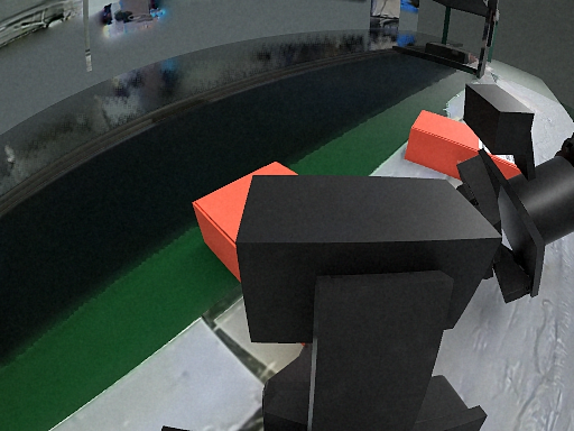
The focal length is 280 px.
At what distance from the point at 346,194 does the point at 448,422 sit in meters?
0.079

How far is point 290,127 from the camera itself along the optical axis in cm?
45.9

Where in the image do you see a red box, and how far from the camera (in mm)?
[223, 248], 212 mm

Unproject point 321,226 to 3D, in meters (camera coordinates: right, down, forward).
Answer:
(0.005, 0.002, 0.040)

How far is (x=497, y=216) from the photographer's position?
5.58 inches

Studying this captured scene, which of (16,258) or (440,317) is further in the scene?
(16,258)

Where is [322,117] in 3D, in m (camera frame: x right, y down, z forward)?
(0.065, -0.181, 0.492)

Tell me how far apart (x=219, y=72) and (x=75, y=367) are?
82.8 cm

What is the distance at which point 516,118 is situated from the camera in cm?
9.6

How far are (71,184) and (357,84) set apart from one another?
0.682 m

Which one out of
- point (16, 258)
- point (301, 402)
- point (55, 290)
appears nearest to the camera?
point (301, 402)

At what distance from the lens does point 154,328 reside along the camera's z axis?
199mm

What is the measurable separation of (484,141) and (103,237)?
14.09 inches

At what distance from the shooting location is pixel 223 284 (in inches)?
9.18

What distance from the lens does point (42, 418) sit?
122 mm

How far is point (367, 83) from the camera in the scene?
0.678 m

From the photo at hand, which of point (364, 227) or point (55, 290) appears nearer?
point (364, 227)

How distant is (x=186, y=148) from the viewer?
41.7cm
